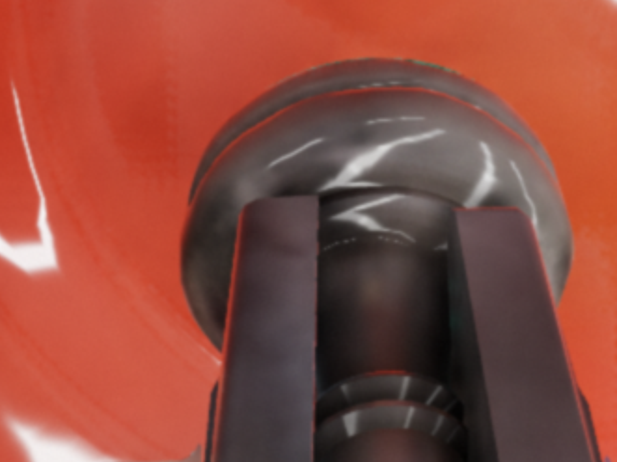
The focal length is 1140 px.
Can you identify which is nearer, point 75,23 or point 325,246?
point 325,246

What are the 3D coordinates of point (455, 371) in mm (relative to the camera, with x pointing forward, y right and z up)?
(93, 12, -11)

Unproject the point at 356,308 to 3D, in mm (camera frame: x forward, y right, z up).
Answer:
(94, 4, -6)

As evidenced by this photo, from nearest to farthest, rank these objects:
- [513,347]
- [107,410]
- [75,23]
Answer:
[513,347] → [75,23] → [107,410]

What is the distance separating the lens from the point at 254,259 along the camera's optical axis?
8.7cm

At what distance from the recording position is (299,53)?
139mm

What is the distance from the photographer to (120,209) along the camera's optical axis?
0.156 m

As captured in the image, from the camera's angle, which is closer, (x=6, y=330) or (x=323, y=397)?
(x=323, y=397)

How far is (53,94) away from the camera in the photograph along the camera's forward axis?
143 millimetres

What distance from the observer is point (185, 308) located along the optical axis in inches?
6.61

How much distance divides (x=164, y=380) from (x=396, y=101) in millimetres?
89

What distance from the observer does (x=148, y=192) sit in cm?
15.4

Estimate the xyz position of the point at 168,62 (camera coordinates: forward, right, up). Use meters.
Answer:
(0.141, -0.017, 0.021)

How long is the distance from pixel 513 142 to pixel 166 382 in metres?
0.090

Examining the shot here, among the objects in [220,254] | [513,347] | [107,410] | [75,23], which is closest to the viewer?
[513,347]

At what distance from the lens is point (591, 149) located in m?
0.147

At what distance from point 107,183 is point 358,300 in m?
0.068

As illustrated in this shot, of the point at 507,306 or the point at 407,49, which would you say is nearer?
the point at 507,306

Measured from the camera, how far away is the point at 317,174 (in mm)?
96

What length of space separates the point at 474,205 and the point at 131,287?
78mm

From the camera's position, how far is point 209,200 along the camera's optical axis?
9.9 cm
